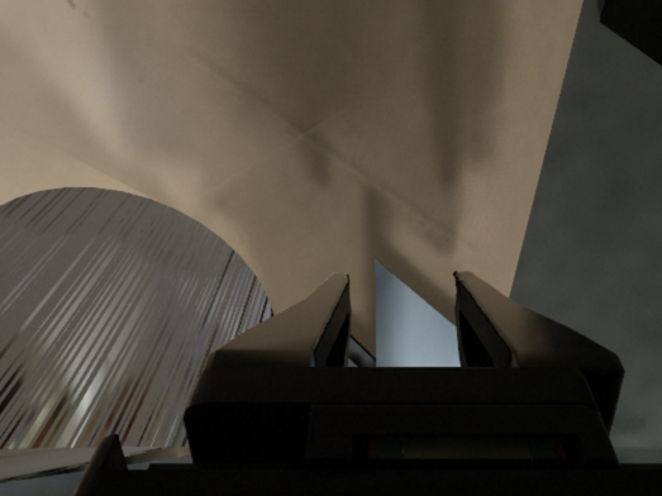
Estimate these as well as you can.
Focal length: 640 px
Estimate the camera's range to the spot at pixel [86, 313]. 164 mm
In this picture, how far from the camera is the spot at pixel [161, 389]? 168 mm
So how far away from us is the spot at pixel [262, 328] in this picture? 132 mm
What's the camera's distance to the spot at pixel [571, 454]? 97 mm
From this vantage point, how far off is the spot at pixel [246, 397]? 106 mm
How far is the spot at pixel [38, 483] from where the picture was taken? 135 mm
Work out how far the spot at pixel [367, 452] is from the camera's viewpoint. 100 mm
